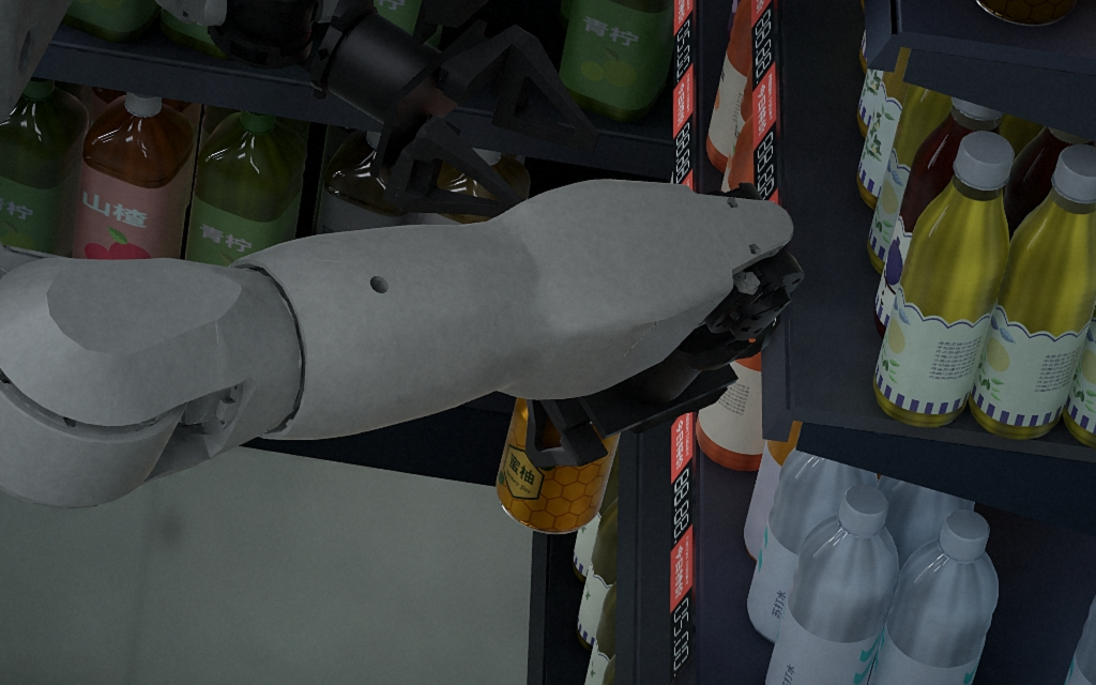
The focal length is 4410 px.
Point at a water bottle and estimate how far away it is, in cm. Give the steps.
Location: (835, 593)
Edge pixels: (788, 595), (885, 621)
Size in the image = √((885 - 788)² + (621 - 595)²) = 100 px
Physical size ≈ 6.6 cm
Depth = focal length × physical size / size in the image = 4410 × 6.6 / 100 = 291.1 cm
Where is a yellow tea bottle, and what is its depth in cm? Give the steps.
Location: (952, 298)
Edge pixels: (897, 290), (990, 316)
Size in the image = √((990 - 897)² + (316 - 290)²) = 97 px
Physical size ≈ 5.9 cm
Depth = focal length × physical size / size in the image = 4410 × 5.9 / 97 = 268.2 cm
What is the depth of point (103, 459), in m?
2.176
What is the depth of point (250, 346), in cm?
222.3
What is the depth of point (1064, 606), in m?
3.066
